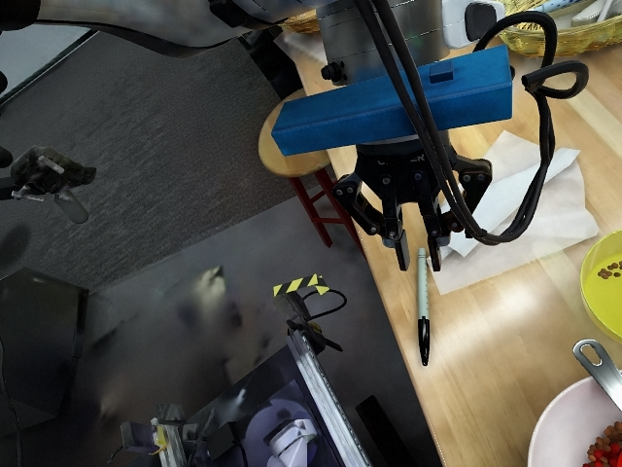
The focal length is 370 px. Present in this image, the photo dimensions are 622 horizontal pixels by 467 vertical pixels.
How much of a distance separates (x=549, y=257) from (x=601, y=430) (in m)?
0.17

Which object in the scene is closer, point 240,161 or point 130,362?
point 130,362

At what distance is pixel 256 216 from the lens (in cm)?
187.2

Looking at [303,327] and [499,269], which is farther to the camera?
[303,327]

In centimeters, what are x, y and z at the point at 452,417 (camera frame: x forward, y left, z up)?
(38.4, -14.6, -19.0)

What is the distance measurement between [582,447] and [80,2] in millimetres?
468

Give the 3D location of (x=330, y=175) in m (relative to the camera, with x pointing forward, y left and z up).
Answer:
(1.790, -0.096, 0.278)

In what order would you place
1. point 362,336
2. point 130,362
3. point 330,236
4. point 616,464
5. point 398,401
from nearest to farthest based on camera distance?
1. point 616,464
2. point 398,401
3. point 362,336
4. point 330,236
5. point 130,362

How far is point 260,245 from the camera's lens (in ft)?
5.84

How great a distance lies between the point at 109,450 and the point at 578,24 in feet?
6.88

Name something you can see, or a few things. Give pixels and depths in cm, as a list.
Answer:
- marker (423, 290): 44.1 cm

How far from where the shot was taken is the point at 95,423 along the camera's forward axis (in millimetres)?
1738

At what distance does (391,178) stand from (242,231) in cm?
161.1

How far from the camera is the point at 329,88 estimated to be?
665mm

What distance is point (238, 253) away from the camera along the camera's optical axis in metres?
1.82

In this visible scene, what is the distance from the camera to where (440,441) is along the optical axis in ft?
1.25

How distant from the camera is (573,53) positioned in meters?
0.48

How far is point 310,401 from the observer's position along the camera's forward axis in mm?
567
